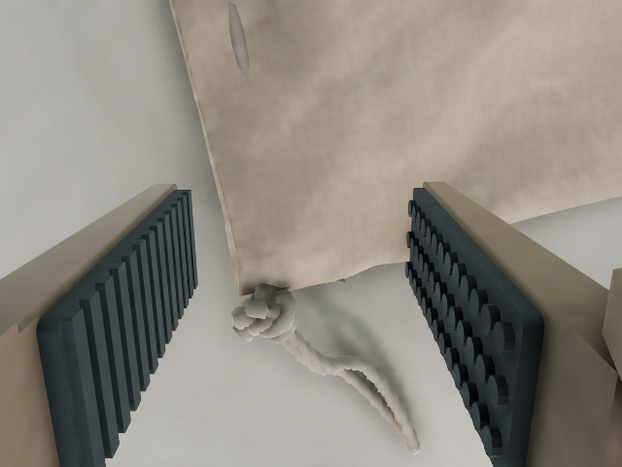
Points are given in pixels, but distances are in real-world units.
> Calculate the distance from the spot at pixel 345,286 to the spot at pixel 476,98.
Around 66 mm.
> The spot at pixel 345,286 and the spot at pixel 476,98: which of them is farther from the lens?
The spot at pixel 345,286.
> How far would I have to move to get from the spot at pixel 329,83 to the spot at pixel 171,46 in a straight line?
Around 46 mm.
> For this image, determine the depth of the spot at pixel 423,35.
Around 130 mm.
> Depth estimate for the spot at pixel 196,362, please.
Around 171 mm.
